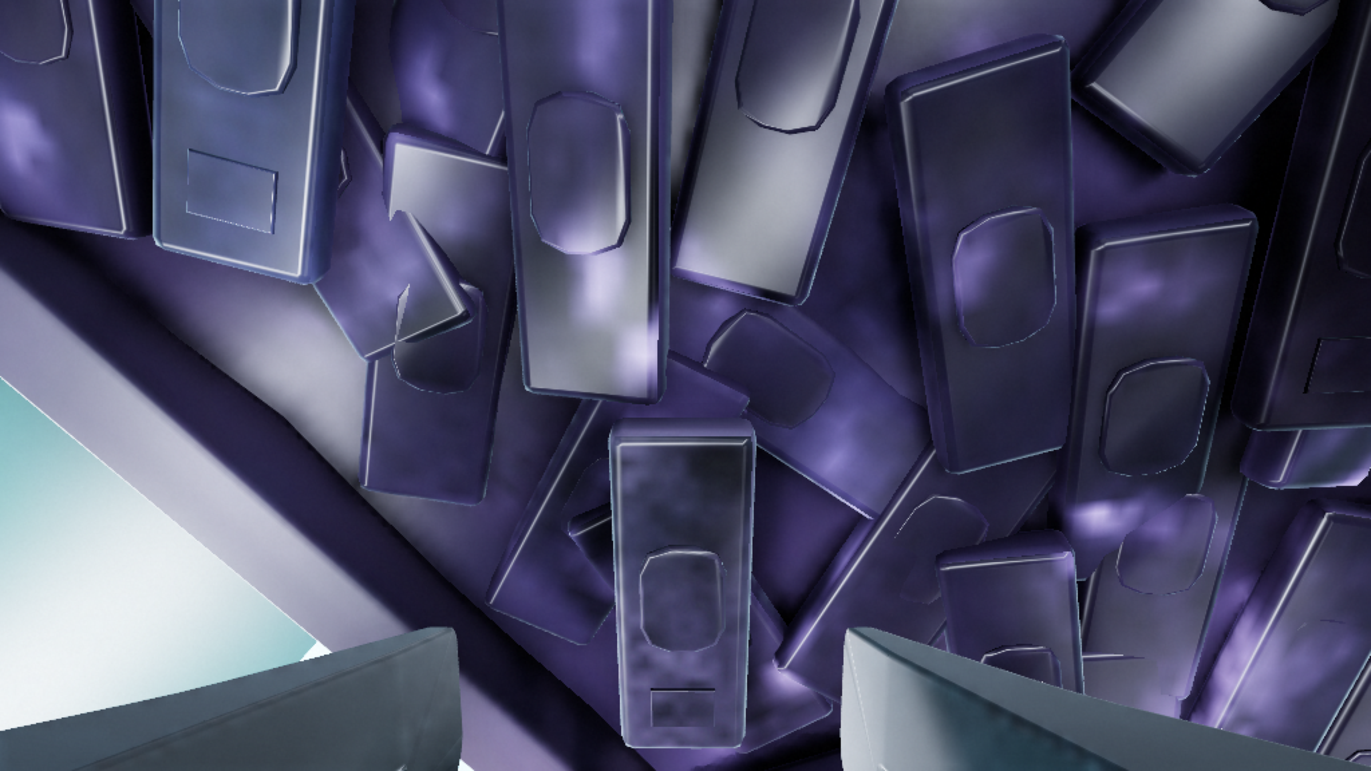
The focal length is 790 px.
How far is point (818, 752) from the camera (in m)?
0.12
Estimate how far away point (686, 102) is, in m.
0.08
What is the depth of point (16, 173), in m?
0.08
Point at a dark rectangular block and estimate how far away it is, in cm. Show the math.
Location: (702, 643)
Opposite edges: (614, 582), (751, 582)
Apparent span = 751 - 614 = 137 px
Actual span ~ 1.6 cm
Depth = focal length * actual span / apparent span = 790 * 1.6 / 137 = 9.2 cm
